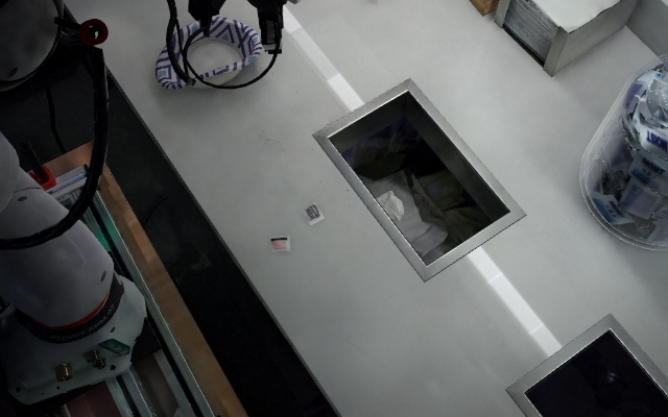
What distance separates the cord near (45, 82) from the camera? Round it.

~139 cm

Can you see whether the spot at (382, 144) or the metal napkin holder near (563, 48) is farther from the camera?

the spot at (382, 144)

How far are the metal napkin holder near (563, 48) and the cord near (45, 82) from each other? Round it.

~90 cm

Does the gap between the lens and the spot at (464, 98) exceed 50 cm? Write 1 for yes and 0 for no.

1

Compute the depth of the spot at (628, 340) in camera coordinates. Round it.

~105 cm

